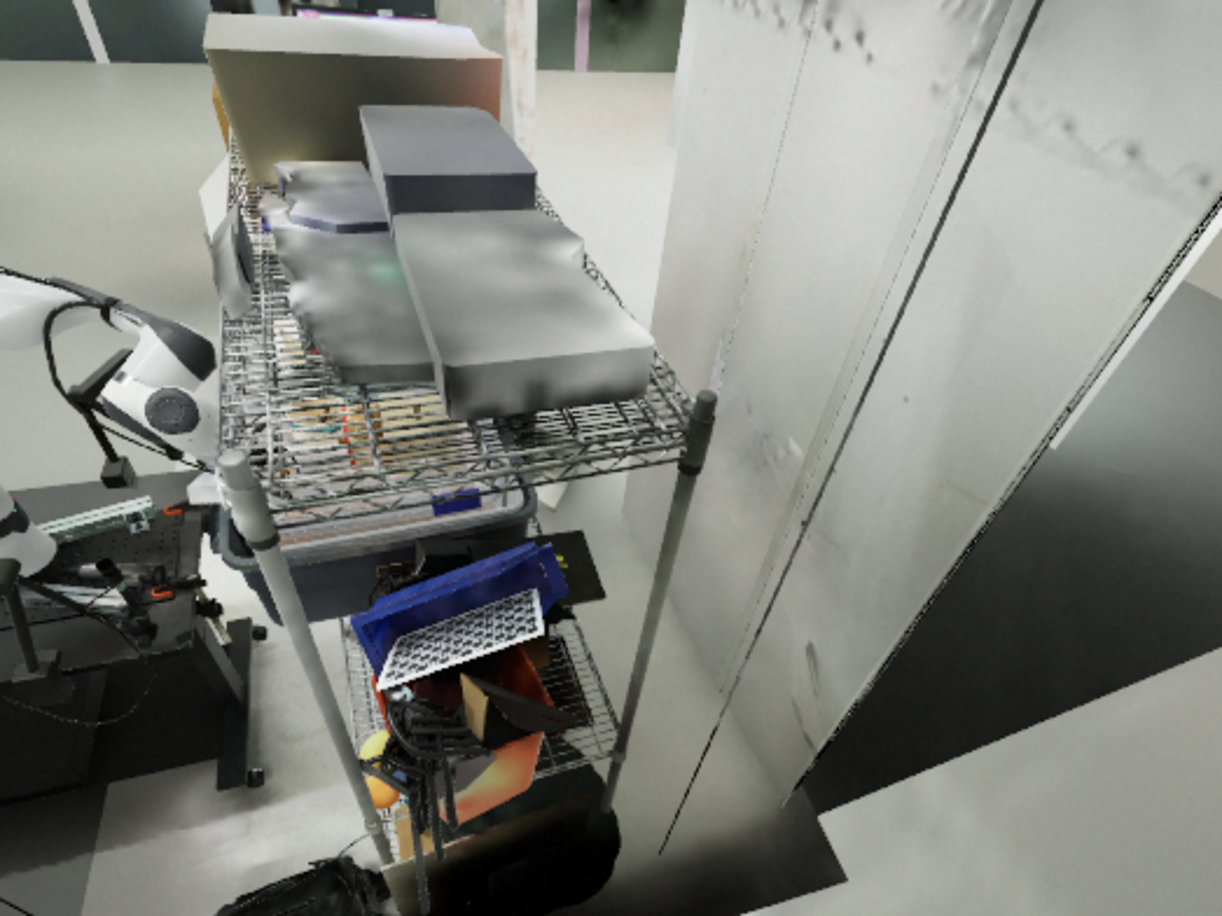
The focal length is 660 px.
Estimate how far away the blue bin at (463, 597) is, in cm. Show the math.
Real span ≈ 37.2 cm
Edge pixels: (361, 644), (560, 569)
Apparent span = √((560 - 361)² + (644 - 569)²) = 213 px
Depth = focal length × real span / apparent span = 660 × 37.2 / 213 = 115.3 cm
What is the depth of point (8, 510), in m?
1.367
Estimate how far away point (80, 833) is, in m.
1.811
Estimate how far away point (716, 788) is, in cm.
207.3
